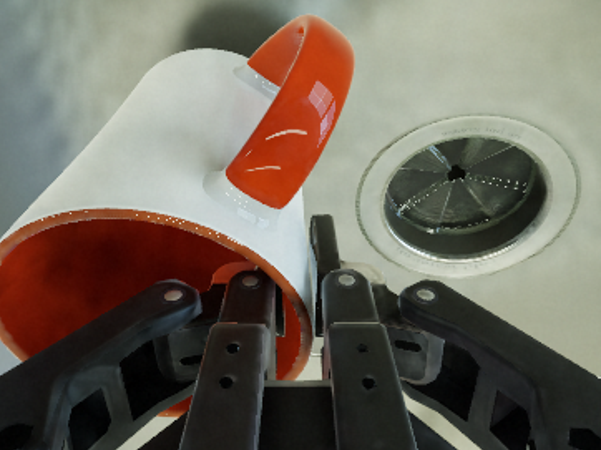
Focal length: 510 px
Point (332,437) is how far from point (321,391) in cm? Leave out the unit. 1.1
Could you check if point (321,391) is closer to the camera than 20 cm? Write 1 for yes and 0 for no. 1
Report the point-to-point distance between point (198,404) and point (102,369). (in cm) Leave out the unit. 3.0
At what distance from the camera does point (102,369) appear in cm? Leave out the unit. 10.7
